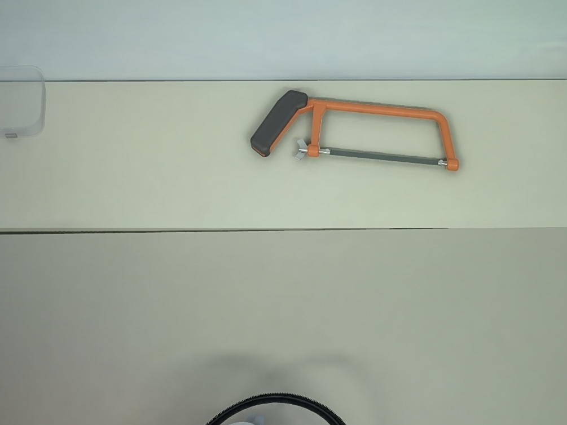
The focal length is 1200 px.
Find the depth of the spot at pixel 492,52. Answer: The depth of the spot at pixel 492,52 is 1.43 m.
What is the Euclidean distance between the spot at pixel 447,181 and the orange hacksaw at 273,132? Answer: The estimated distance from the orange hacksaw at 273,132 to the spot at pixel 447,181 is 0.22 m.
Tell me how far into the scene the orange hacksaw at 273,132 sits, measured from the camera. Answer: The distance between the lens and the orange hacksaw at 273,132 is 1.44 m.
The spot at pixel 21,58 is how far from the spot at pixel 257,335? Answer: The direct distance between the spot at pixel 257,335 and the spot at pixel 21,58 works out to 0.45 m.
Report the depth value at the spot at pixel 257,335. Answer: The scene depth at the spot at pixel 257,335 is 1.36 m.
What's the depth of the spot at pixel 287,95 in this frame? Answer: The distance from the camera to the spot at pixel 287,95 is 1.46 m.
Work out how far the spot at pixel 522,200 is from the spot at pixel 287,95. Answer: Straight-line distance, the spot at pixel 522,200 to the spot at pixel 287,95: 0.31 m.
